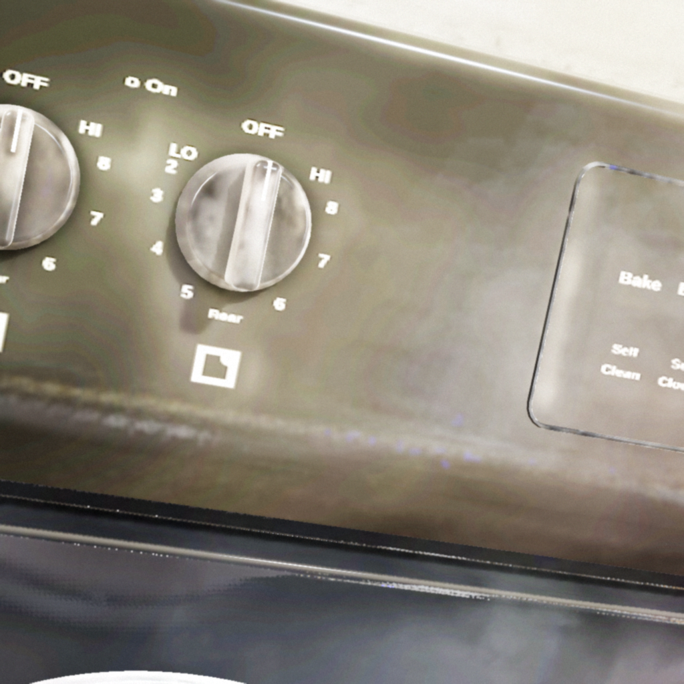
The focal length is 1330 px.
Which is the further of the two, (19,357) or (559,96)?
(559,96)

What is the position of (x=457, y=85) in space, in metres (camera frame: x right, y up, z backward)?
(0.039, 0.087, -0.450)

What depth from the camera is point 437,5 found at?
1.722 ft

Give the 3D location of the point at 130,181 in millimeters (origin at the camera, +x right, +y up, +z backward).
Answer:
(-68, 51, -426)

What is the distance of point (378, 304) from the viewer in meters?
0.453

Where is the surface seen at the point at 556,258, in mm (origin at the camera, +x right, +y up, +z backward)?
(75, 29, -467)

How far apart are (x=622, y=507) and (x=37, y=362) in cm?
21.9

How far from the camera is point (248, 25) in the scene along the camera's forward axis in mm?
429

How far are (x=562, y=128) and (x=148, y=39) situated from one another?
0.145 meters

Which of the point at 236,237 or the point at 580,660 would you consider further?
the point at 580,660

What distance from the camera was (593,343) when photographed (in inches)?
18.71

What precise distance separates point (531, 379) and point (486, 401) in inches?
0.71

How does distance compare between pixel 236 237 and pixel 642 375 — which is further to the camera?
pixel 642 375

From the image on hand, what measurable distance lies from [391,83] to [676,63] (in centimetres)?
16.9

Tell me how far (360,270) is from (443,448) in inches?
2.76

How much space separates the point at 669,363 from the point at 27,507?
9.34 inches

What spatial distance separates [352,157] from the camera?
0.443 metres

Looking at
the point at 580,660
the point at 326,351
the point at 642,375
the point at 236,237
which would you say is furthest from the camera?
the point at 580,660

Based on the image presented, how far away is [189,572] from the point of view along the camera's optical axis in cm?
48.2

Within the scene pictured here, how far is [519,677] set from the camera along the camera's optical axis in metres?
0.531

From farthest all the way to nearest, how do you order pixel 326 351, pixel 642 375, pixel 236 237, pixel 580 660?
pixel 580 660 > pixel 642 375 > pixel 326 351 > pixel 236 237

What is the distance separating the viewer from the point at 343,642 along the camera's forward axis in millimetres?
507

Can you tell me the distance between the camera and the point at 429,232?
1.489 ft
